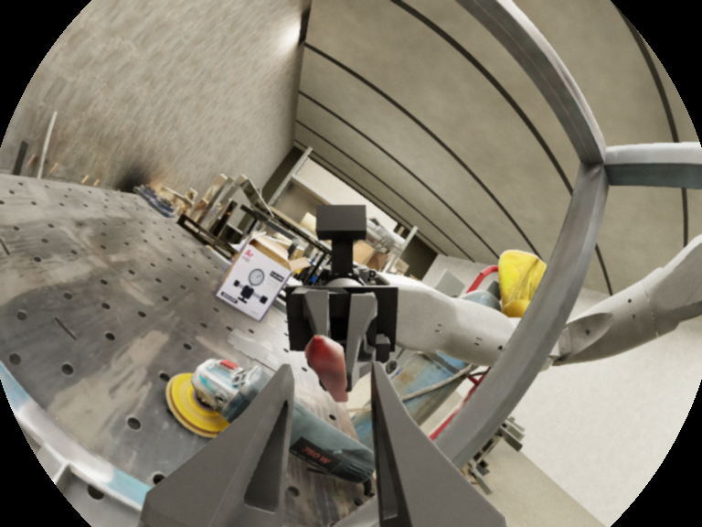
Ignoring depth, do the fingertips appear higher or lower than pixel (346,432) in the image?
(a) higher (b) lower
a
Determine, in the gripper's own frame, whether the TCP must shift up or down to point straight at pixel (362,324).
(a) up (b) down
b
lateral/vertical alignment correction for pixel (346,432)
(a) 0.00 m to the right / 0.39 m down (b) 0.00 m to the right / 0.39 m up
a
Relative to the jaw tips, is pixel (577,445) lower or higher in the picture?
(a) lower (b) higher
a
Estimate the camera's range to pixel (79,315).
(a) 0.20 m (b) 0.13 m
a
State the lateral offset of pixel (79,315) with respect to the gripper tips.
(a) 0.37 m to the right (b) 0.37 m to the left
b
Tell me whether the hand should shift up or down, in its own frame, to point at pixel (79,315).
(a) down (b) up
a
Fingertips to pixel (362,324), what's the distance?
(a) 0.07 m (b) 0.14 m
a
